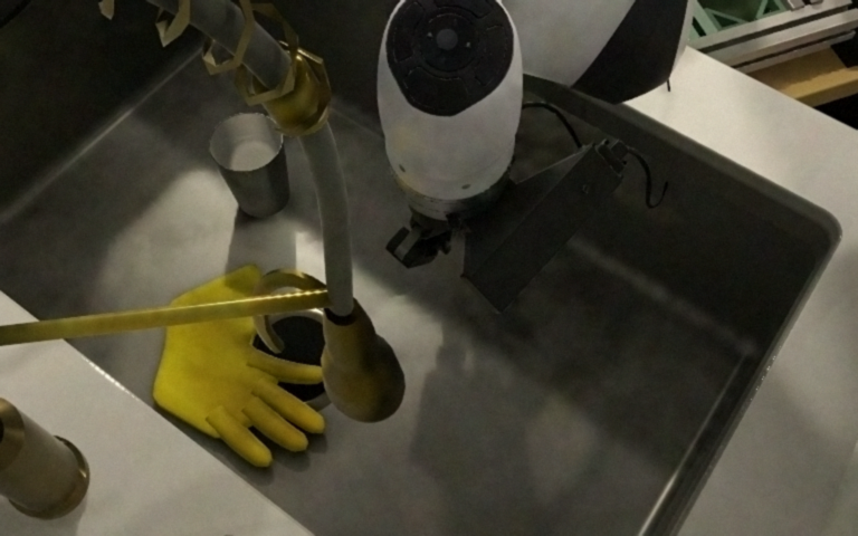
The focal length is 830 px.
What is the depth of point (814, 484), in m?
0.510
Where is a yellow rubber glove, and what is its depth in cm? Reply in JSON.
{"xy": [193, 365], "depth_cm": 76.2}
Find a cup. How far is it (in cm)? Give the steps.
Position in the image: (240, 161)
Edges: (232, 116), (279, 211)
Span in pixels = sqrt((279 - 232)^2 + (211 - 116)^2) = 106 px
True span: about 10.6 cm
Depth = focal length * true span / span in pixels = 830 * 10.6 / 106 = 83.0 cm
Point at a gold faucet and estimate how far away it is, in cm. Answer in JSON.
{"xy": [353, 370], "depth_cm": 39.1}
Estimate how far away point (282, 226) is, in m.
0.850
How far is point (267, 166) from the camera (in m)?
0.771
